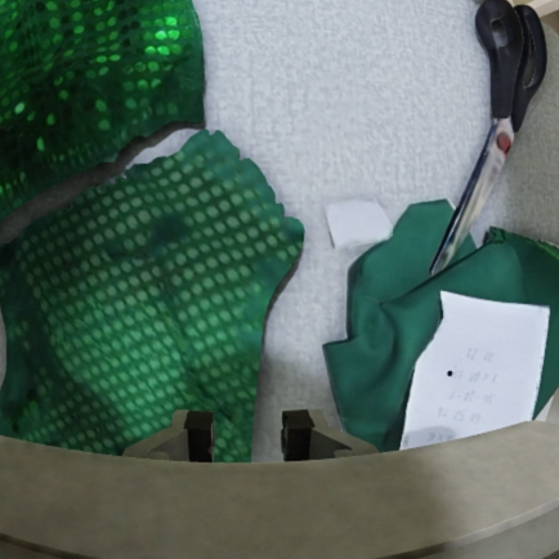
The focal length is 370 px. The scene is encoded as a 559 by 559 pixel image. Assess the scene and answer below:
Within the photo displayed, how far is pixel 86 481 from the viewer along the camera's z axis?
7.1 cm

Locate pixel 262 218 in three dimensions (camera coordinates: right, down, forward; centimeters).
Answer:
(-0.9, -3.3, 20.1)

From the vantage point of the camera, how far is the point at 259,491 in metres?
0.08

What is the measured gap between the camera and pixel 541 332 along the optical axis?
0.627ft

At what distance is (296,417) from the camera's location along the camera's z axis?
13.1 cm

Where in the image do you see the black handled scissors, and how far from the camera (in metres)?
[505, 67], 0.204 metres

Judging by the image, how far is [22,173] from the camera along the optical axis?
156mm

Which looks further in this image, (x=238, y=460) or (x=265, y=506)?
(x=238, y=460)

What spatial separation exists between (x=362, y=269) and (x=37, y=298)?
0.641 ft

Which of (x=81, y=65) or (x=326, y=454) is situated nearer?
(x=326, y=454)

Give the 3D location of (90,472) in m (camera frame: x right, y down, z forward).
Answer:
(-0.044, 0.048, 0.075)

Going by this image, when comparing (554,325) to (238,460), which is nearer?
(238,460)

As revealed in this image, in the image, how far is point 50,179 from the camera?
0.17m

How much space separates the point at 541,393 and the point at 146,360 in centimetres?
34.5

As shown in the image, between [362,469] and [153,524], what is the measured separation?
0.05 meters

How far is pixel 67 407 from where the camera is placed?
20.3 centimetres

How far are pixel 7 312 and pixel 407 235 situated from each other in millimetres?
256

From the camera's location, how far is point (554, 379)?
0.945 feet

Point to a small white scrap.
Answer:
(369, 214)
